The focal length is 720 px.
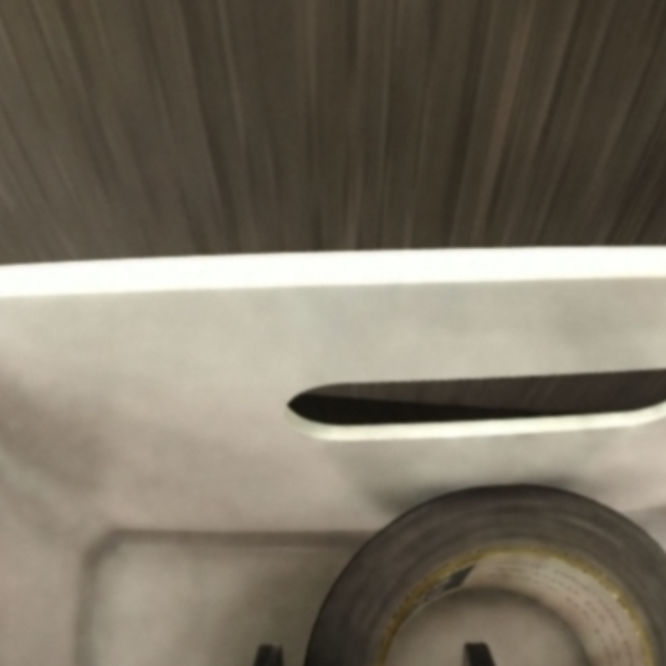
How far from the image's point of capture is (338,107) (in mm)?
378

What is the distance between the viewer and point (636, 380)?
631 mm

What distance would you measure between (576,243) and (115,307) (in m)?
0.398

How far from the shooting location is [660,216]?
425mm

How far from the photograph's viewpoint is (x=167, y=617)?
0.779ft

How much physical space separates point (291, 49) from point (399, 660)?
28.5cm

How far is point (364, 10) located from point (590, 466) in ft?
0.774

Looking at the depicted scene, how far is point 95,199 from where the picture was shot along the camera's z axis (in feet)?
1.546

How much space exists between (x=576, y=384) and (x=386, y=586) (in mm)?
503

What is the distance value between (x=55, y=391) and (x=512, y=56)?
0.280m

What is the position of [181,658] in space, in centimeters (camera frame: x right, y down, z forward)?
(-5.3, 11.4, 23.0)

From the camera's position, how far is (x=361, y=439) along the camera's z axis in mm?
174

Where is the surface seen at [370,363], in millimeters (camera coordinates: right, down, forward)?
(7, 6, 141)

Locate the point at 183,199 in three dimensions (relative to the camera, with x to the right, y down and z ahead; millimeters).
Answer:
(-99, -88, 463)

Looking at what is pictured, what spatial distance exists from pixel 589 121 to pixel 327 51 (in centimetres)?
14.8

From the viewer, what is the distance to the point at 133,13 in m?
0.331

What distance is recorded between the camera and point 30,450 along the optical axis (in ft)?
0.601

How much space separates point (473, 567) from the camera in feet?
0.672
